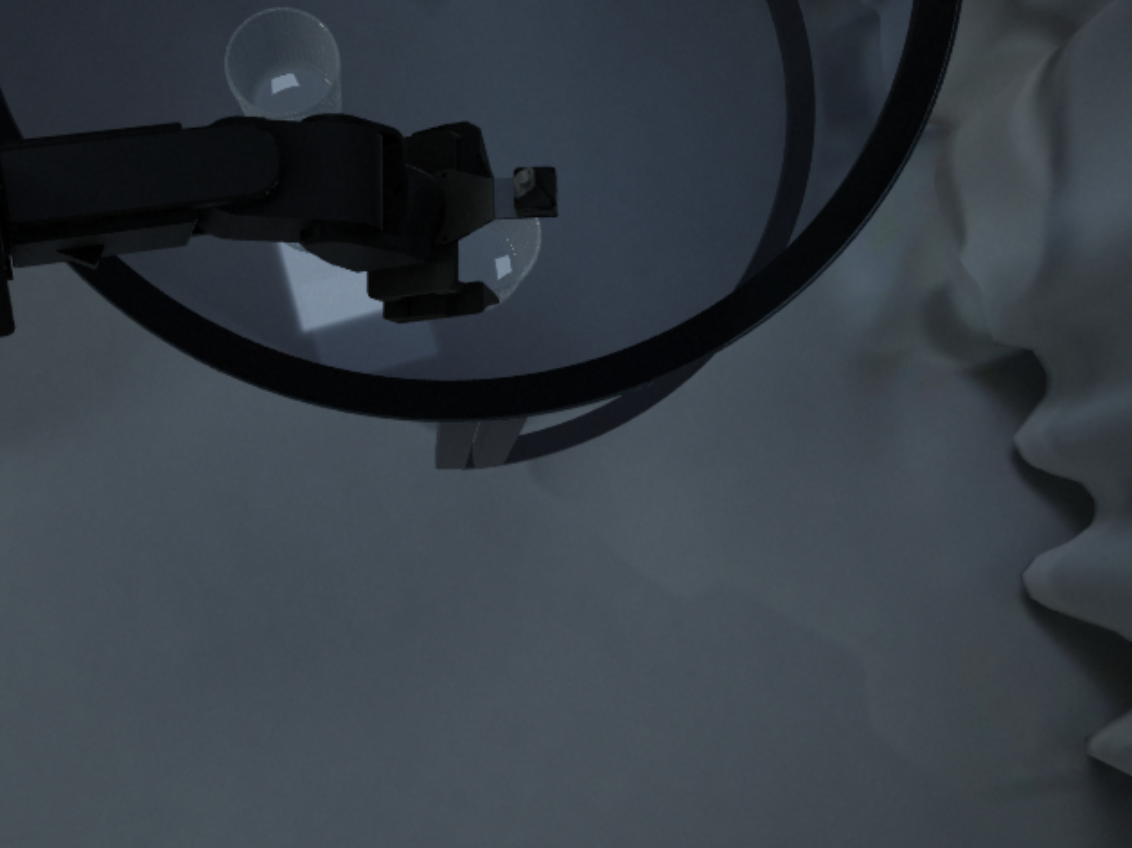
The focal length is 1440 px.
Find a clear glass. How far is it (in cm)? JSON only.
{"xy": [283, 83], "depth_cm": 107.6}
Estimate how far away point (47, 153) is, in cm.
76.3
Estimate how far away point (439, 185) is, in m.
0.896
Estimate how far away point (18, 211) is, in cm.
75.5
